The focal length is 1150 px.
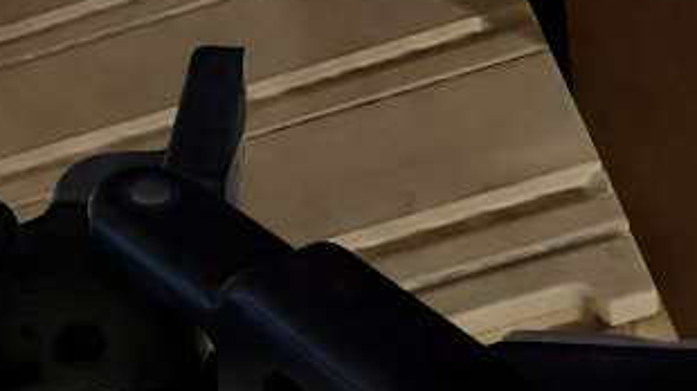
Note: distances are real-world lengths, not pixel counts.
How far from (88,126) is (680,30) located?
1.268ft

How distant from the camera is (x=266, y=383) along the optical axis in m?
0.10

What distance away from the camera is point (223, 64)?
0.15 meters

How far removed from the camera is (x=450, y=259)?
1.831 ft

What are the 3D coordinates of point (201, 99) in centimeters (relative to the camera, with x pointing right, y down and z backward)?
(-1.8, -1.2, -13.9)

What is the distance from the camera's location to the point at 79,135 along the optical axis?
0.70 meters

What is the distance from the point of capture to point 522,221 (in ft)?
1.85

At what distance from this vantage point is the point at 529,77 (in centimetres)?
63.3

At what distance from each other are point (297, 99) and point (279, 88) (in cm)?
2.6

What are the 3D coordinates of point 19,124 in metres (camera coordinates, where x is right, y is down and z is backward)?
(-0.206, -0.044, -0.723)

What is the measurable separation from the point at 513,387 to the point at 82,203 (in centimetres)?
5.8

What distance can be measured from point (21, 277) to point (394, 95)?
0.55m

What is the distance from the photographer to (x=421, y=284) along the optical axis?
0.56m

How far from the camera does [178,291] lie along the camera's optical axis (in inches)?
4.13

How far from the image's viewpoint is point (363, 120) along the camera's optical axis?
64.3 cm

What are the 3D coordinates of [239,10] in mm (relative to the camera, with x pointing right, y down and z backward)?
(-70, -120, -747)
